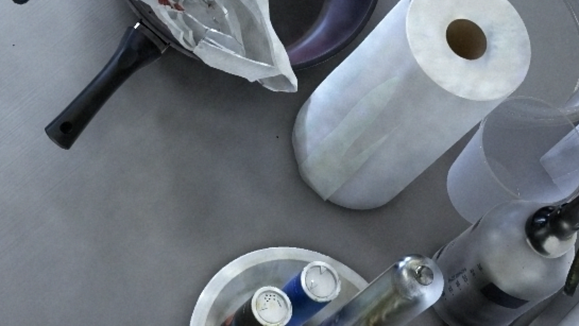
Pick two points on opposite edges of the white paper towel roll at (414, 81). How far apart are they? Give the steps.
True size ≈ 13.0 cm
Edge pixels: (368, 36), (467, 132)
Size in the image = √((467 − 368)² + (132 − 36)²) = 138 px
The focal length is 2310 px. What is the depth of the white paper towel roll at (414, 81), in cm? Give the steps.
Distance from the camera = focal length × true size / size in the image = 2310 × 13.0 / 138 = 217.6 cm
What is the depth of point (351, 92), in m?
2.213
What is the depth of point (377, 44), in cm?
216.9
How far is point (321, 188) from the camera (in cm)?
231.6
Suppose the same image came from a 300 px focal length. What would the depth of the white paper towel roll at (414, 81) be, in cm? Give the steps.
Distance from the camera = focal length × true size / size in the image = 300 × 13.0 / 138 = 28.3 cm
